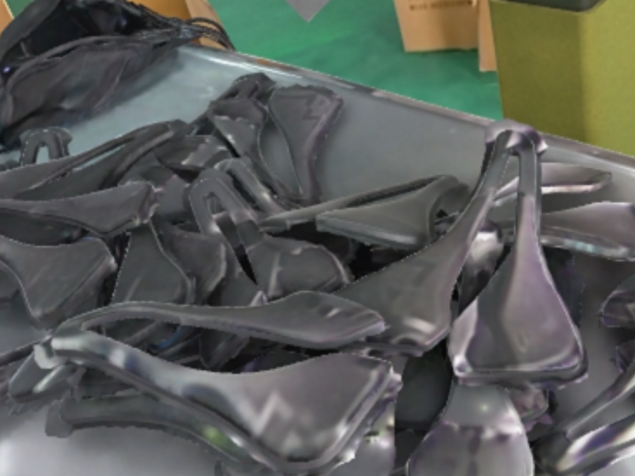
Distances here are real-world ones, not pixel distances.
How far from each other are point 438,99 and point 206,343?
1.874m

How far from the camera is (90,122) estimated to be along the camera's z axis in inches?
41.82

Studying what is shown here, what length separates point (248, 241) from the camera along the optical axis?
2.179 ft

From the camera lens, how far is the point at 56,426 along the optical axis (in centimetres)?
65.5

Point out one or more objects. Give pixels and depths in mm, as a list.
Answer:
- black bag (63, 83): 1054 mm
- saddle (532, 348): 534 mm

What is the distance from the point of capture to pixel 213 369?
1.952 ft

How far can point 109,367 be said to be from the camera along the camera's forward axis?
0.543 metres

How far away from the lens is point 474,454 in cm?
50.1

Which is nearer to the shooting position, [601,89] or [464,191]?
[464,191]

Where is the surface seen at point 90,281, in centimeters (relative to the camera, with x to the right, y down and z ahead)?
(-16.9, 3.3, 65.5)

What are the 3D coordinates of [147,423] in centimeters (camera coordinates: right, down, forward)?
(-11.9, 13.1, 61.3)

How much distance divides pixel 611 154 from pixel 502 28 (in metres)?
0.301

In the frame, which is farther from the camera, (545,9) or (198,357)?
(545,9)

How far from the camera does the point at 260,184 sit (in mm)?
792

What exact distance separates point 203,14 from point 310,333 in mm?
1584

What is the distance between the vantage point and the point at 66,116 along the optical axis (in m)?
1.060

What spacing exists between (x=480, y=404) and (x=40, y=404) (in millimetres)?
294
